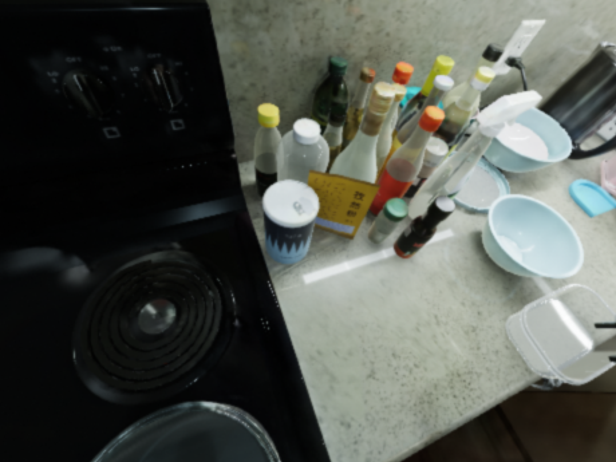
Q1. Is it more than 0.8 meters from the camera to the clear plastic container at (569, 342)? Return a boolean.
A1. false

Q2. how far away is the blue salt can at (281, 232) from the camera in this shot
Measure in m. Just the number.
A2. 0.411

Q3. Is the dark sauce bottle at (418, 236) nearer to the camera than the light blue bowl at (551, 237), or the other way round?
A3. dark sauce bottle

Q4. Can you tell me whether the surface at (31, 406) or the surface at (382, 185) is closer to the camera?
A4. surface at (31, 406)

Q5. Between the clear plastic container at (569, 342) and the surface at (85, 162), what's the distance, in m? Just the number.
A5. 0.833

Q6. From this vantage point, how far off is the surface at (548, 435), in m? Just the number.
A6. 0.924

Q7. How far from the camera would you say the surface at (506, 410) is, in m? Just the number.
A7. 1.072

